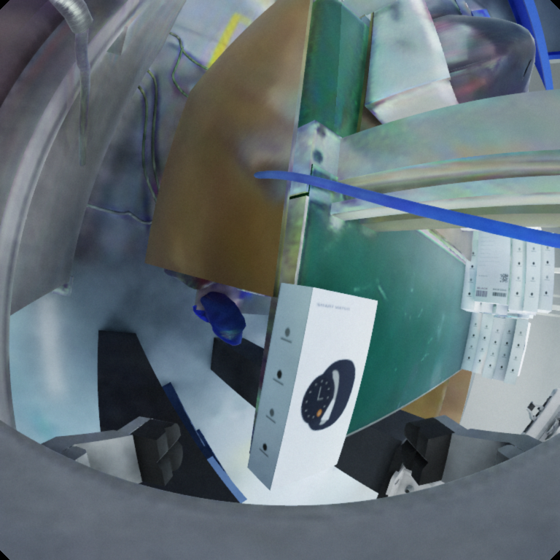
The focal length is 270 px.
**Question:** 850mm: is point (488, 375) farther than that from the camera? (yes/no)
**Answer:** No

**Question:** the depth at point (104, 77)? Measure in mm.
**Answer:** Estimated at 269mm.

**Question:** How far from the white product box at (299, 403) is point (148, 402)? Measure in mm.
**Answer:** My estimate is 384mm.

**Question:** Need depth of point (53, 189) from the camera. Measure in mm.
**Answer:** I'd say 266mm.

